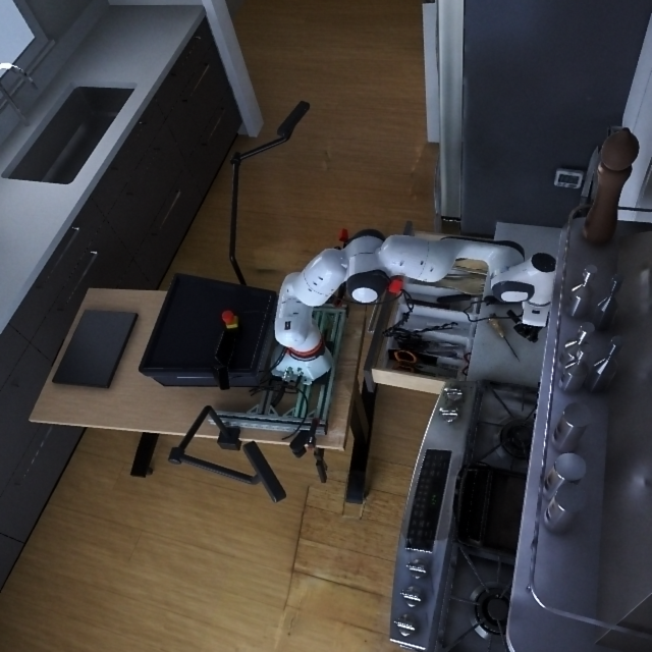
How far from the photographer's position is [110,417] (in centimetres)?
225.0

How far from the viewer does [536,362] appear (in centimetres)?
189.8

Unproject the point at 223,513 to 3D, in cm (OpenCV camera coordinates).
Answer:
(-46.0, 84.4, 275.4)

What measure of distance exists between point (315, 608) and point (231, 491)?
638 millimetres

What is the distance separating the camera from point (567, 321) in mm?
1058

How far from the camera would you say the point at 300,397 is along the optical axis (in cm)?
213.4

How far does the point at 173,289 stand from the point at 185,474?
1.04 m

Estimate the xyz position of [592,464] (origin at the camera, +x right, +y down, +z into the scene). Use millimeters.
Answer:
(400, 207, 921)

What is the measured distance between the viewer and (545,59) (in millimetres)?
1658

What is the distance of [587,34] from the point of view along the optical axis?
1568 millimetres

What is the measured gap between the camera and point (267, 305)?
7.199 feet

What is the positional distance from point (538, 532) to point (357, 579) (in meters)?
1.83

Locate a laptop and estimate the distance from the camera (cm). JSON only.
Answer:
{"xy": [95, 356], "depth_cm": 239.0}

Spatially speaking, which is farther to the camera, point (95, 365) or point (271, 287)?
point (271, 287)

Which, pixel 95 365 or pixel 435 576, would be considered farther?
pixel 95 365

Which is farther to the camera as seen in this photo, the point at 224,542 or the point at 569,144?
the point at 224,542

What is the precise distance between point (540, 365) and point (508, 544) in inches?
22.69

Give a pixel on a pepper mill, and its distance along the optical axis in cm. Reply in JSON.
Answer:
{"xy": [622, 154], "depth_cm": 95.3}

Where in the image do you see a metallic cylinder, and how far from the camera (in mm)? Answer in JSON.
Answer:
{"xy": [573, 503], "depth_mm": 797}

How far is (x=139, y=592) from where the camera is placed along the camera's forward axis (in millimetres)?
2624
